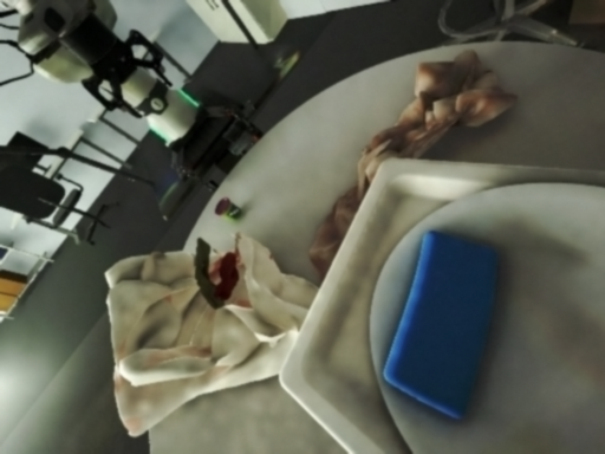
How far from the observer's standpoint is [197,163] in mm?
881

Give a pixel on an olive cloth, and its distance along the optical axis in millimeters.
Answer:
(205,250), 553 millimeters

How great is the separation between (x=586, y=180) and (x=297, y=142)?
0.598m

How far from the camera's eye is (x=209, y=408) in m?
0.518

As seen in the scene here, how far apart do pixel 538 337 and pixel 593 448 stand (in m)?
0.059

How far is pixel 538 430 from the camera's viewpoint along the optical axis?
0.565 feet

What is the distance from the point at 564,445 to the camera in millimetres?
164

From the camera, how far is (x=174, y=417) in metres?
0.559

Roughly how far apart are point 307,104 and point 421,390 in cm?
74.4

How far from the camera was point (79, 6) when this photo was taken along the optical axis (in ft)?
1.433

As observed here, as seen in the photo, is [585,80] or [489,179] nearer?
[489,179]

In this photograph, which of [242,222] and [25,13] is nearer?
[25,13]

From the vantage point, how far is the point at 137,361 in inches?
17.09

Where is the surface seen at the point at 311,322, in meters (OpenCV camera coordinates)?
(0.009, 0.098, 0.290)

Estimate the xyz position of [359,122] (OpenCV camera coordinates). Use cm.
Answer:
(12.7, -23.1, 62.3)

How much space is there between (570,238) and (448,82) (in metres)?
0.372

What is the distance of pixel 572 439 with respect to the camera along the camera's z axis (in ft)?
0.536

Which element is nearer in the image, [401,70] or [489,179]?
[489,179]
